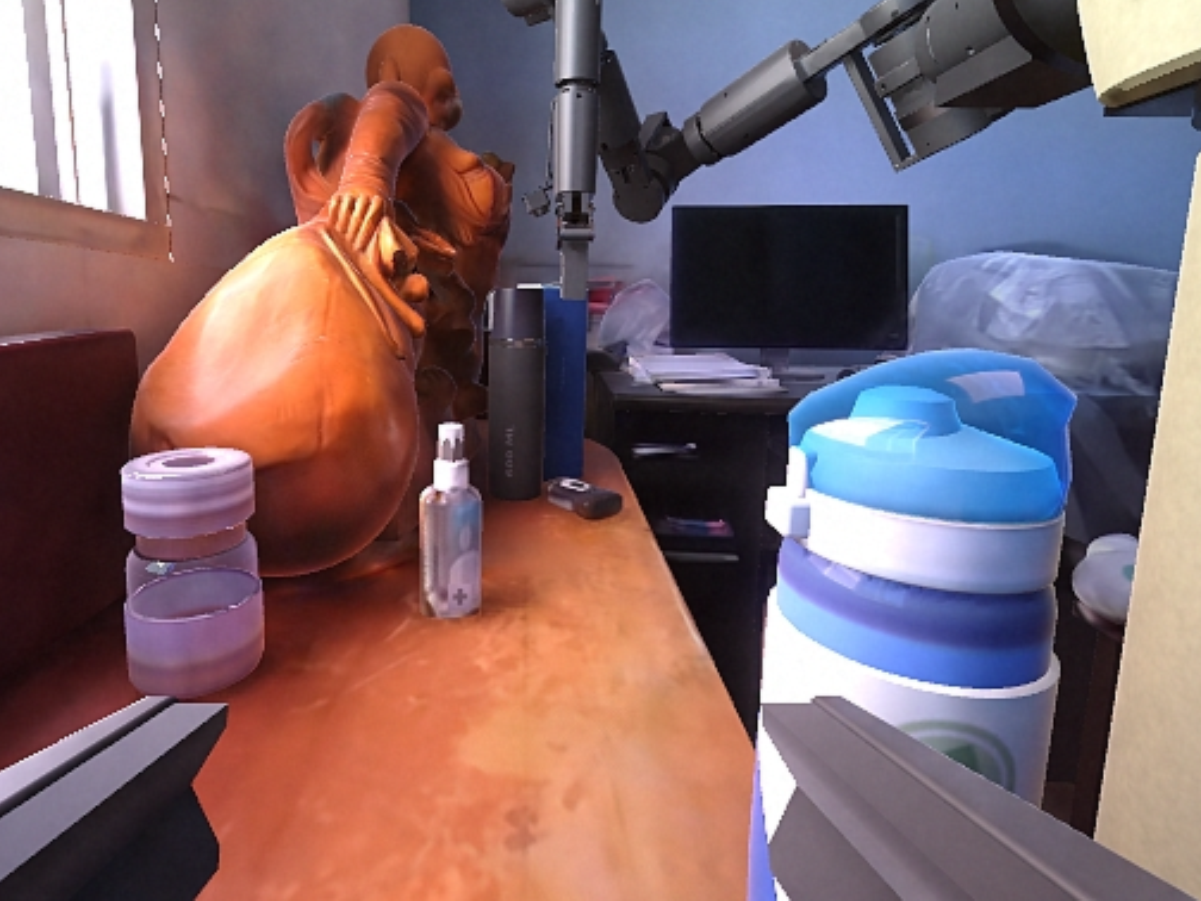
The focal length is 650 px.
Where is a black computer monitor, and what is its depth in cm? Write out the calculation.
Pixel: (751, 256)
Opposite edges: (669, 293), (907, 293)
Apparent size = 907 - 669 = 238 px
True size ≈ 48.6 cm
Depth = focal length * true size / apparent size = 650 * 48.6 / 238 = 132.7 cm
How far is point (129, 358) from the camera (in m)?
0.485
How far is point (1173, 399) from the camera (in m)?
0.302
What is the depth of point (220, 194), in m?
0.701
